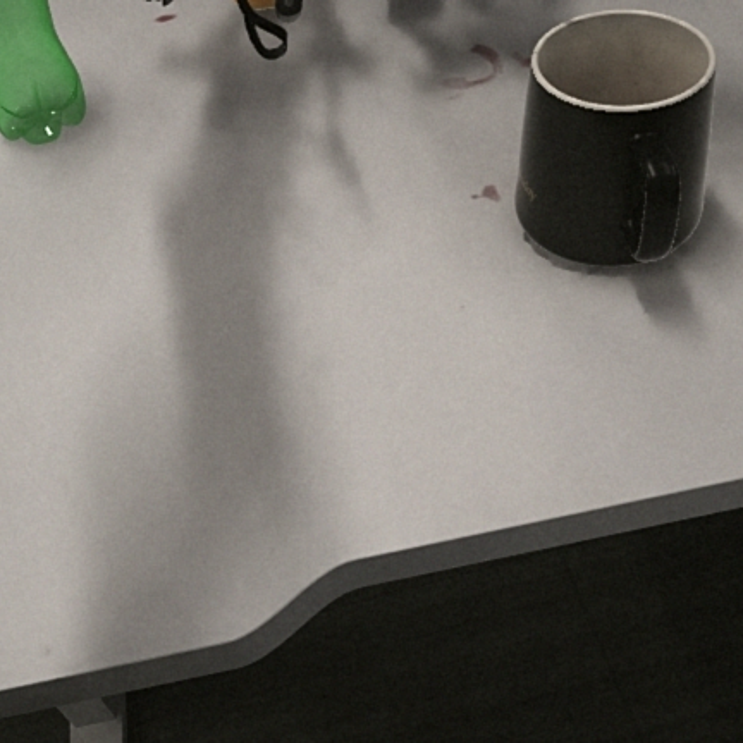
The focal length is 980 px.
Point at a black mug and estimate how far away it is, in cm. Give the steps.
Location: (654, 76)
Opposite edges: (601, 266), (629, 10)
Size in the image = sqrt((629 - 601)**2 + (266 - 10)**2) = 258 px
Physical size ~ 12.4 cm
Depth = focal length * physical size / size in the image = 980 * 12.4 / 258 = 47.1 cm
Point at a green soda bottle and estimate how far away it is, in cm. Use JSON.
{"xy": [19, 40], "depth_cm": 56.9}
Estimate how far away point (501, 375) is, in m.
0.458
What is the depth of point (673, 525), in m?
1.225
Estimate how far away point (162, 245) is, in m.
0.548
